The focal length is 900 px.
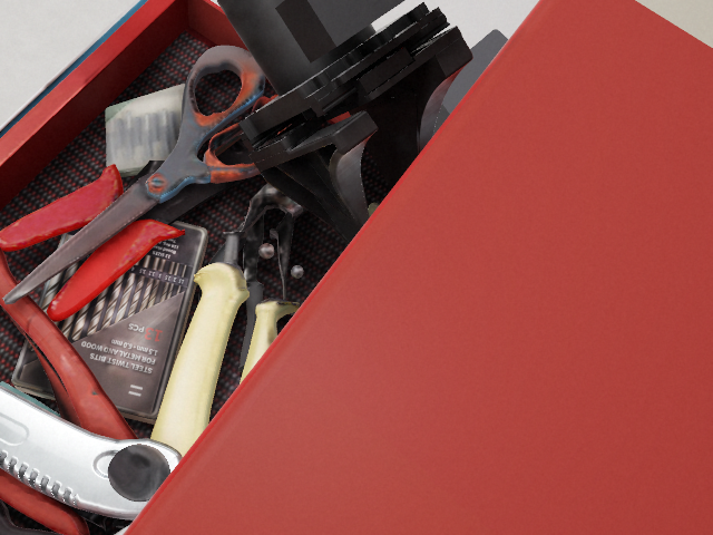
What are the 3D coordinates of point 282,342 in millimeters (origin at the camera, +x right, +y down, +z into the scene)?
(-27, 27, 325)

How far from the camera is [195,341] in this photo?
1.492 ft

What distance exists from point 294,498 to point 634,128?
211 millimetres

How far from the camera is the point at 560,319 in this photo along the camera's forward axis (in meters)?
0.34

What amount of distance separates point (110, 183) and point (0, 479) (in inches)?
6.42

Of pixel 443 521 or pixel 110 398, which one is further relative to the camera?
pixel 110 398

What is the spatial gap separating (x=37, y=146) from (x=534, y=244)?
283 mm

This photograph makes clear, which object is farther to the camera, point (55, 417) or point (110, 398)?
point (110, 398)

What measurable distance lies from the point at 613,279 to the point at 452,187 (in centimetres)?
7.2

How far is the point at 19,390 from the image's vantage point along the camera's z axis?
1.475 ft

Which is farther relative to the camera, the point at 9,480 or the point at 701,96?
the point at 9,480

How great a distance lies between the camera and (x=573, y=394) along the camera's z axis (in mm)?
332

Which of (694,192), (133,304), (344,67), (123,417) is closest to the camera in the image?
(694,192)

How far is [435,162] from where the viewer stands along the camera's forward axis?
362mm

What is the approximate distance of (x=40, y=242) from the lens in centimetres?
49.0

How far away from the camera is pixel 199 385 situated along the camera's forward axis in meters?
0.45

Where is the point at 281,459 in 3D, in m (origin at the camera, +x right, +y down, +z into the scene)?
(-0.026, 0.066, 0.308)

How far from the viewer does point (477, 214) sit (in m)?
0.35

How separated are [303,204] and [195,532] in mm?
225

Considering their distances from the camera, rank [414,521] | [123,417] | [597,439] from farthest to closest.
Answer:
[123,417], [597,439], [414,521]

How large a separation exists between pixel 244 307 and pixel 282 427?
0.19 metres

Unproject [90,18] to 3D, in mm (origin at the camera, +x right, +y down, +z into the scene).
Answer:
(-478, -448, 1615)

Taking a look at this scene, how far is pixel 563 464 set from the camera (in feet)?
1.05
